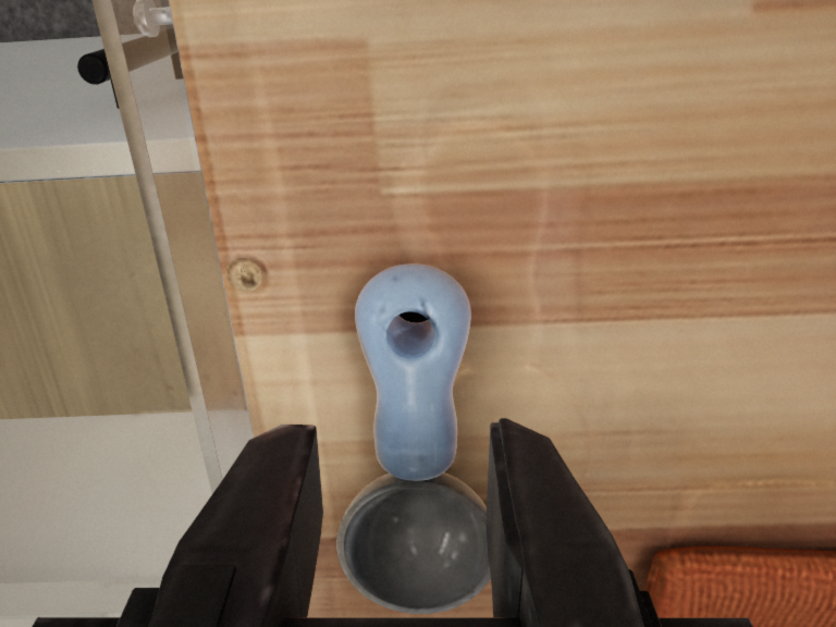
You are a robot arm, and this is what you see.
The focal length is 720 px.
Operator: Robot, how far are your fingertips from the spot at (248, 136), in m?
Robot: 0.071 meters.
Operator: What's the distance from the claw tips to the scoop at (437, 544), in m?
Robot: That's about 0.050 meters.
Operator: Tell me how to nudge the arm so it's aiming right at the spot at (751, 494). (Unit: m)
Robot: 0.085 meters right and 0.030 meters down in the end effector's frame.
Operator: Would the hand remain short of the spot at (751, 494) following a 0.053 meters forward move along its axis? True or false?
Robot: False.
Operator: Give the lateral move that would center the gripper on the spot at (367, 496). (Unit: m)
Robot: My estimate is 0.008 meters left.
Operator: How far away along the pointing direction is the spot at (367, 496) from the gripper fingertips, in m?
Robot: Close to 0.015 meters.
